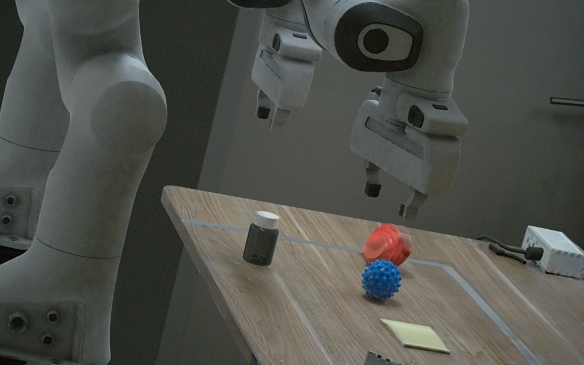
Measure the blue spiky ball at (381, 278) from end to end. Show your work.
Physical size: about 6.2 cm
Endpoints: (378, 299), (384, 259)
Apparent size = sqrt((384 - 378)^2 + (299 - 259)^2) = 40 px
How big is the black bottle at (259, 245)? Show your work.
Physical size: about 6.0 cm
Endpoints: (255, 265), (264, 228)
Apparent size = sqrt((264 - 255)^2 + (265 - 228)^2) = 38 px
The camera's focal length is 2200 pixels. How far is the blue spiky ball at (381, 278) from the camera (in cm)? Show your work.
Distance = focal length * physical size / apparent size = 2200 * 6.2 / 40 = 341.0 cm
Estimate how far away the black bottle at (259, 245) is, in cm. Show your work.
Distance = focal length * physical size / apparent size = 2200 * 6.0 / 38 = 347.4 cm
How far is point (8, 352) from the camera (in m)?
2.69
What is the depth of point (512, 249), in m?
3.85
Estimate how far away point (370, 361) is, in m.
3.01
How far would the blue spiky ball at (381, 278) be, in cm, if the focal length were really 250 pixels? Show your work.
Distance = focal length * physical size / apparent size = 250 * 6.2 / 40 = 38.8 cm
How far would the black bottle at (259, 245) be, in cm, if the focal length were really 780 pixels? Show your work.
Distance = focal length * physical size / apparent size = 780 * 6.0 / 38 = 123.2 cm
